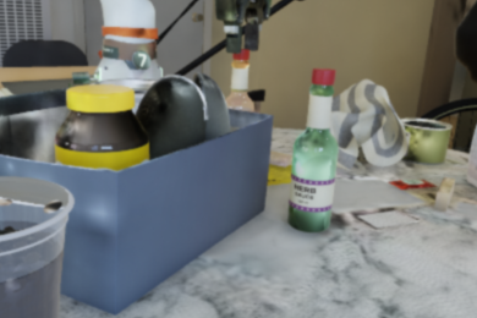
how long is the thing, the green bottle located at [305, 175]
Answer in centimetres. Number only. Answer: 15.8
Teleop here, how wide is the green bottle located at [305, 175] so I can set the jaws (centimetres)? Number only. Answer: 4.8
Find the depth of the green bottle located at [305, 175]. Answer in centimetres. Number only. Answer: 52.4
